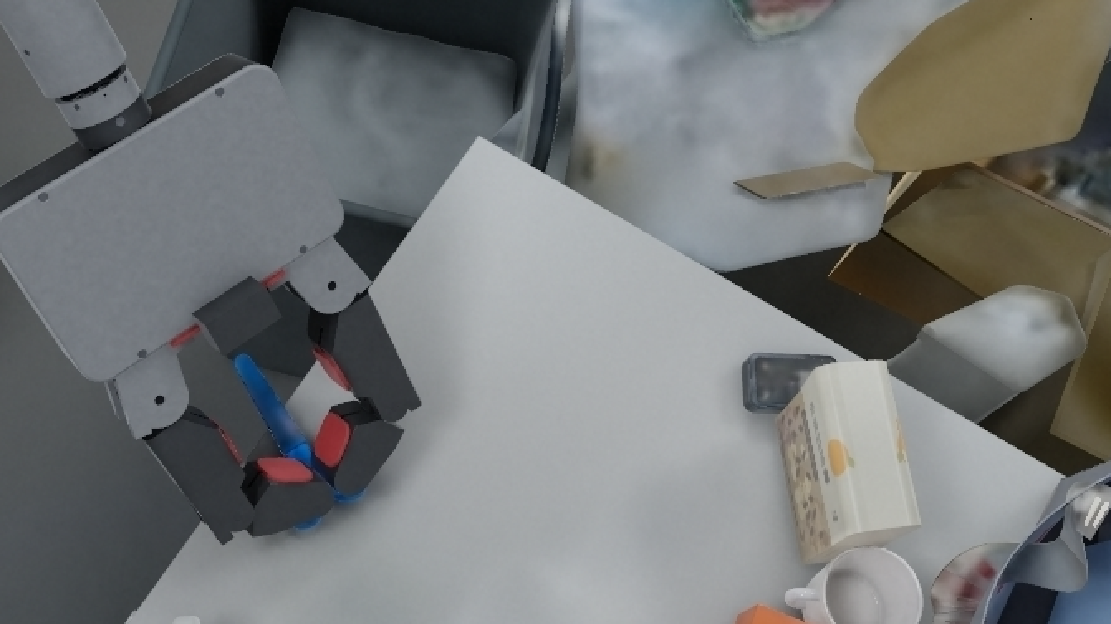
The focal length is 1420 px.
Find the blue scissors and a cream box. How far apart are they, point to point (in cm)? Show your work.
Blue scissors: pixel (274, 417), depth ≈ 94.0 cm
Cream box: pixel (870, 467), depth ≈ 85.9 cm
Difference across the image ≈ 37.6 cm
Depth difference = 94.0 - 85.9 = 8.1 cm
Total distance = √(difference across the image² + depth difference²) = √(37.6² + 8.1²) = 38.5 cm
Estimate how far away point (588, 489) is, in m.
0.957
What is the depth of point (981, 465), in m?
0.995
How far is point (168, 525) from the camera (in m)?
1.750
